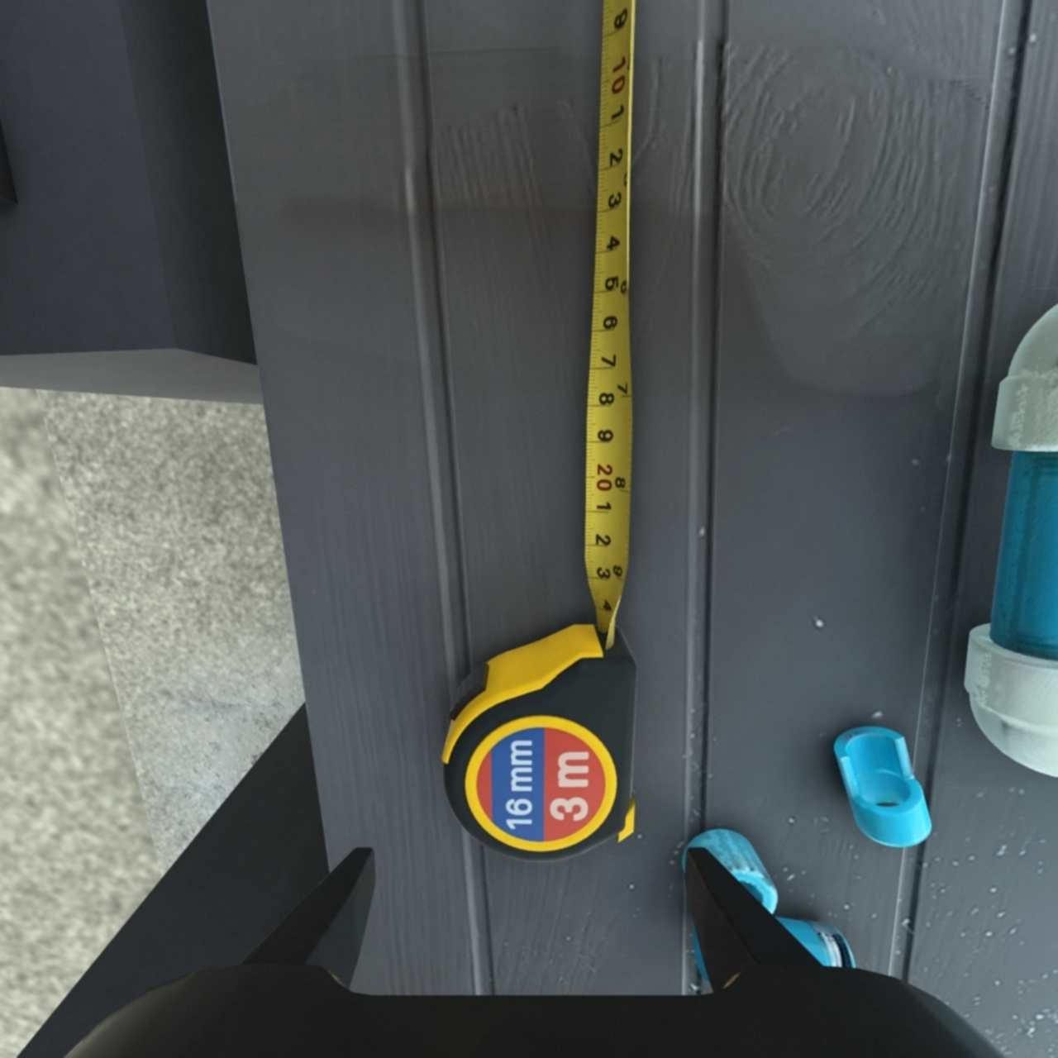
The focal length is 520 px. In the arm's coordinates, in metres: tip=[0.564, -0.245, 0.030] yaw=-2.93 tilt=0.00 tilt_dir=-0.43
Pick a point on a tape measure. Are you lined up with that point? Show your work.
Tape measure: pixel (545, 747)
Going straight down, the gripper lands at: (530, 793)
Offset right in the picture ≈ 0.004 m
Offset up in the picture ≈ 0.014 m
Picture right, in the arm's axes = (cos(yaw), sin(yaw)) = (cos(-2.93), sin(-2.93)) = (-0.978, -0.210)
Picture up, in the arm's axes = (-sin(yaw), cos(yaw)) = (0.210, -0.978)
Move = offset right × picture right + offset up × picture up = 0.004 × (-0.978, -0.210) + 0.014 × (0.210, -0.978) = (-0.001, -0.015) m
Goal = tip + move = (0.564, -0.245) + (-0.001, -0.015) = (0.563, -0.260) m
Distance to move = √((-0.001)² + (-0.015)²) = 0.015 m
Lined up (within 0.02 m)? 0.015 < 0.02, so yes
